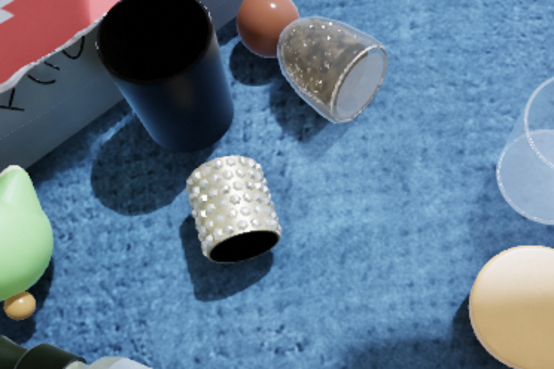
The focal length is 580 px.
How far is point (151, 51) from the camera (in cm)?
20.4
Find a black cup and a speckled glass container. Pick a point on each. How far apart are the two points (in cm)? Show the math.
Black cup: pixel (176, 43), depth ≈ 20.5 cm
Speckled glass container: pixel (338, 75), depth ≈ 18.7 cm
Difference in the image plane ≈ 5.8 cm
Depth difference = 20.5 - 18.7 = 1.8 cm
Straight-line distance = √(difference in the image plane² + depth difference²) = √(5.8² + 1.8²) = 6.1 cm
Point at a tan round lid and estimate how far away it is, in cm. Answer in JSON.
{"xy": [532, 313], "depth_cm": 17.3}
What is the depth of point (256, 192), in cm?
18.4
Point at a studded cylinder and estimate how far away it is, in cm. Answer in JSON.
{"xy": [246, 198], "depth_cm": 17.9}
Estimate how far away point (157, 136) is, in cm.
20.5
